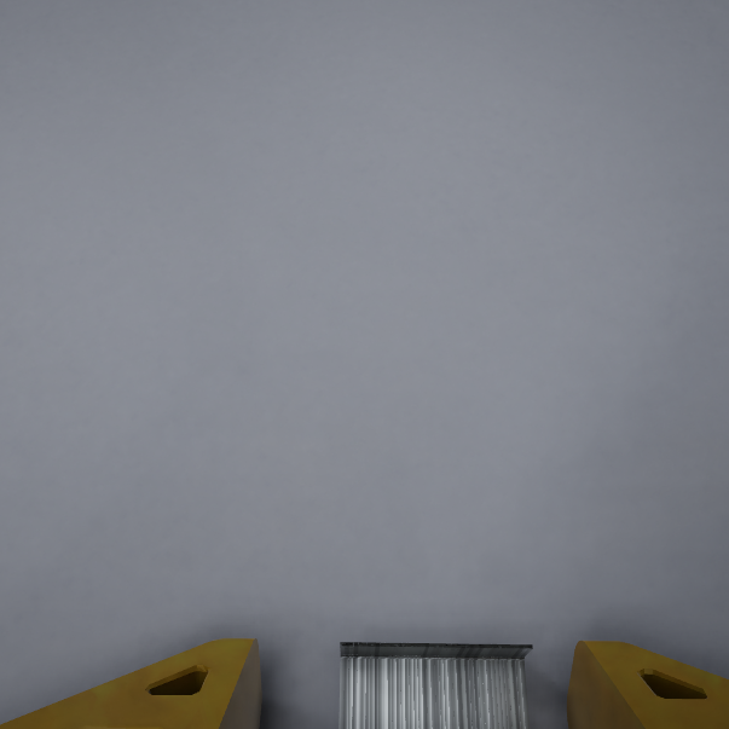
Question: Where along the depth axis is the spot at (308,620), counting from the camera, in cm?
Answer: About 10.7 cm.

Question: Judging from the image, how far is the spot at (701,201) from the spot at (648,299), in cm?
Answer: Roughly 2.4 cm.

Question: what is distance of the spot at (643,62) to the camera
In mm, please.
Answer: Somewhere near 161 mm.

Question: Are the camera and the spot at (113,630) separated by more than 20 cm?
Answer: No.

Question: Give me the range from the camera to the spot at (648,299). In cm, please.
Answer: Approximately 13.3 cm.

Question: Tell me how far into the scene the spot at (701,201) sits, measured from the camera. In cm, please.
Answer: Looks like 14.3 cm.

